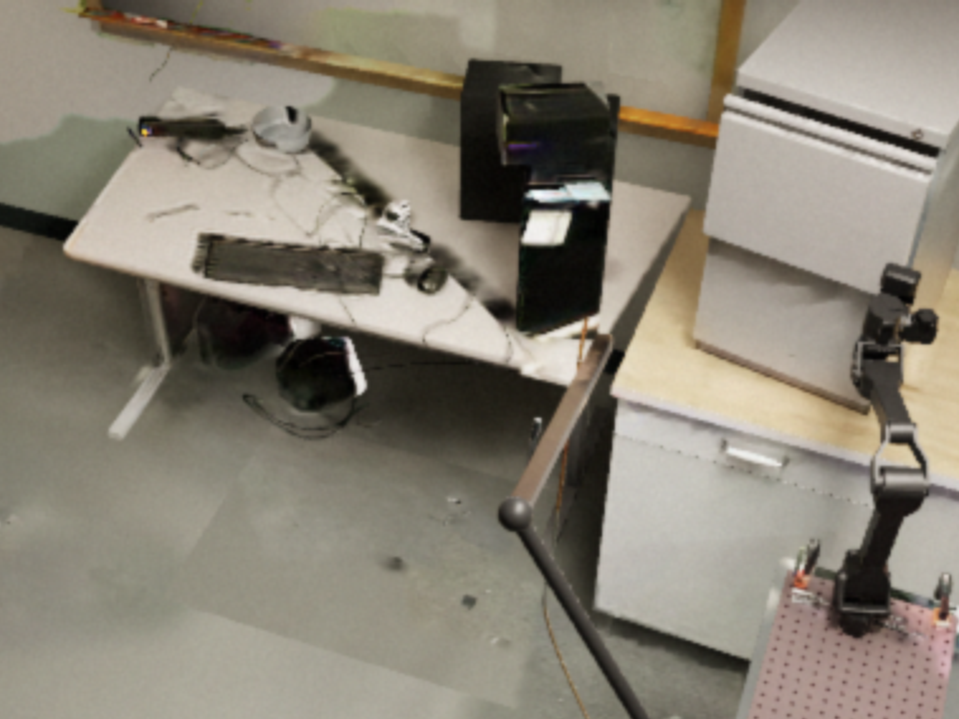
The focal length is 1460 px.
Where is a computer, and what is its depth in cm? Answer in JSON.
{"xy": [568, 294], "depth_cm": 324.0}
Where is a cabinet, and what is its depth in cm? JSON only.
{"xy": [633, 416], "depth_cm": 305.6}
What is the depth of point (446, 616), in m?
3.683
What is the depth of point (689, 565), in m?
3.300
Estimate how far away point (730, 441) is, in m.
2.993
